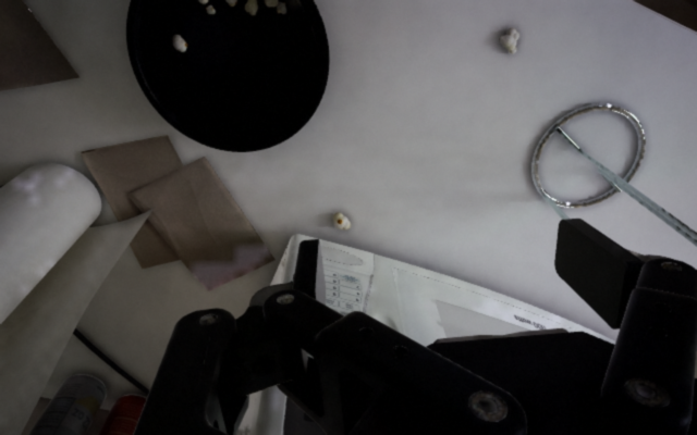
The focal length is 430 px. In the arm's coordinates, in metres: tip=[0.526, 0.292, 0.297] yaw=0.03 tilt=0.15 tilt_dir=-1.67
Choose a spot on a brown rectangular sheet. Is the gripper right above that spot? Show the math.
Brown rectangular sheet: pixel (182, 197)
Spot straight below the gripper: (370, 73)
Error right in the picture ≈ -0.230 m
Error up in the picture ≈ -0.127 m
Picture right, in the arm's axes = (cos(yaw), sin(yaw)) = (cos(0.03), sin(0.03)) = (1.000, 0.030)
Picture up, in the arm's axes = (-sin(yaw), cos(yaw)) = (-0.030, 1.000)
Move = error right * picture right + error up * picture up = -0.230 * (1.000, 0.030) + (-0.127) * (-0.030, 1.000) = (-0.226, -0.134) m
Goal = tip + move = (0.526, 0.292) + (-0.226, -0.134) = (0.300, 0.158) m
Distance to move = sqrt((-0.226)^2 + (-0.134)^2) = 0.263 m
Lined up (within 0.02 m)? 0.263 >= 0.02, so no
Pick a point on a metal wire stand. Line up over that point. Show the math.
Metal wire stand: pixel (613, 181)
Spot straight below the gripper: (370, 73)
Error right in the picture ≈ 0.262 m
Error up in the picture ≈ -0.126 m
Picture right, in the arm's axes = (cos(yaw), sin(yaw)) = (cos(0.03), sin(0.03)) = (1.000, 0.030)
Picture up, in the arm's axes = (-sin(yaw), cos(yaw)) = (-0.030, 1.000)
Move = error right * picture right + error up * picture up = 0.262 * (1.000, 0.030) + (-0.126) * (-0.030, 1.000) = (0.266, -0.118) m
Goal = tip + move = (0.526, 0.292) + (0.266, -0.118) = (0.792, 0.174) m
Distance to move = sqrt(0.266^2 + (-0.118)^2) = 0.291 m
Lined up already (within 0.02 m)? 0.291 >= 0.02, so no
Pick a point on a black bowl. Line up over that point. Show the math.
Black bowl: pixel (264, 67)
Spot straight below the gripper: (370, 73)
Error right in the picture ≈ -0.110 m
Error up in the picture ≈ 0.013 m
Picture right, in the arm's axes = (cos(yaw), sin(yaw)) = (cos(0.03), sin(0.03)) = (1.000, 0.030)
Picture up, in the arm's axes = (-sin(yaw), cos(yaw)) = (-0.030, 1.000)
Move = error right * picture right + error up * picture up = -0.110 * (1.000, 0.030) + 0.013 * (-0.030, 1.000) = (-0.110, 0.010) m
Goal = tip + move = (0.526, 0.292) + (-0.110, 0.010) = (0.416, 0.302) m
Distance to move = sqrt((-0.110)^2 + 0.010^2) = 0.110 m
Lined up already (within 0.02 m)? 0.110 >= 0.02, so no
